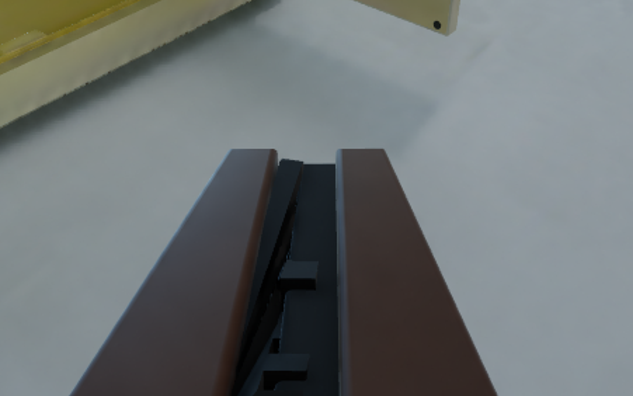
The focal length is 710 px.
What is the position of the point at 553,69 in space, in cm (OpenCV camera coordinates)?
(11.8, -6.3, 35.1)

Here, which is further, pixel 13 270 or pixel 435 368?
pixel 13 270

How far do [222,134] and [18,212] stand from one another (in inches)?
3.54

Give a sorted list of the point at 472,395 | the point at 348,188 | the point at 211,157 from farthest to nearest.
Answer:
the point at 211,157 → the point at 348,188 → the point at 472,395

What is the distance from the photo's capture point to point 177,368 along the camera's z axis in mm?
32

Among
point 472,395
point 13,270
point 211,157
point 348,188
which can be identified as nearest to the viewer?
point 472,395

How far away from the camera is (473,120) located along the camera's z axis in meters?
0.321

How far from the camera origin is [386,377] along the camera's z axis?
31 millimetres

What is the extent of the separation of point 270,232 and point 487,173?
25.8 cm

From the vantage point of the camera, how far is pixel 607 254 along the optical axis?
259mm

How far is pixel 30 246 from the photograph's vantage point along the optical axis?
0.267m

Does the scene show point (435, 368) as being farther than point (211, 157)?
No

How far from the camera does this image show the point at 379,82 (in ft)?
1.132

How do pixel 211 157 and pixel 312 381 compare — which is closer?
pixel 312 381

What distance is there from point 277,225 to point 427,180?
0.248 m

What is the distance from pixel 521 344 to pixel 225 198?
200mm

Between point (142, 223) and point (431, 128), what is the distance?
133 mm

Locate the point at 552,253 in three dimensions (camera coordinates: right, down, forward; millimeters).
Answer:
(88, 21, 260)

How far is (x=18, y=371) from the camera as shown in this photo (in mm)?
226

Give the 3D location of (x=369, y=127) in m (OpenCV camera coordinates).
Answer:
(0.024, -0.032, 0.319)

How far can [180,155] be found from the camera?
0.306 metres

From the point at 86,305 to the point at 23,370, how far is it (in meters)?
0.030

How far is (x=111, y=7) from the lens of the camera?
333 millimetres
